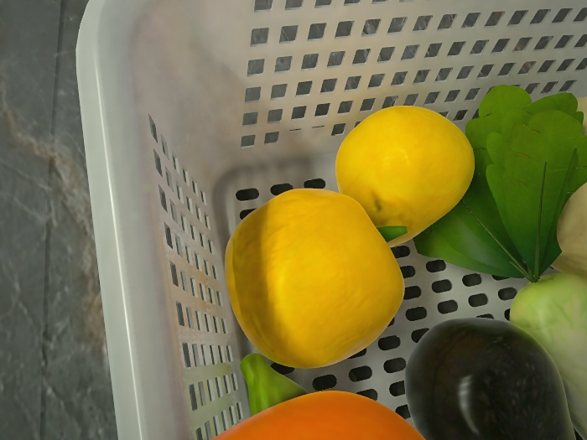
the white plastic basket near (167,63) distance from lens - 17 cm
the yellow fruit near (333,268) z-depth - 17 cm
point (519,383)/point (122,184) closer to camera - point (122,184)
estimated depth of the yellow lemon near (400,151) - 20 cm
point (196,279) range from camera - 17 cm
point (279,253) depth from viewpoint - 18 cm
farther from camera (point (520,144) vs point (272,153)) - point (272,153)
